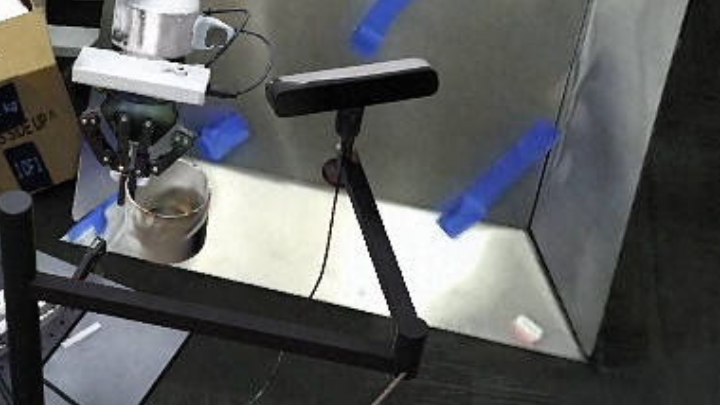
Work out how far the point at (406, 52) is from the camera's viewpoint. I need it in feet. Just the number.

9.6

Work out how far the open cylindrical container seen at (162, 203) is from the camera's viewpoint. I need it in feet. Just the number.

5.5

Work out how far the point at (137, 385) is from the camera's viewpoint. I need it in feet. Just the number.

6.1

